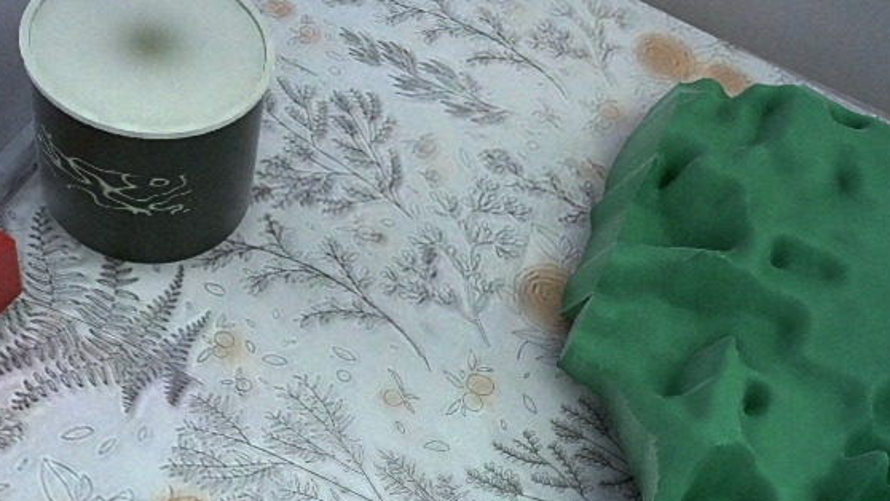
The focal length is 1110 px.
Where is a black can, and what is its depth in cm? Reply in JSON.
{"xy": [109, 182], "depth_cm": 46.9}
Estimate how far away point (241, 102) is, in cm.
45.7
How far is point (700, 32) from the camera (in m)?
0.692
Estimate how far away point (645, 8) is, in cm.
69.6
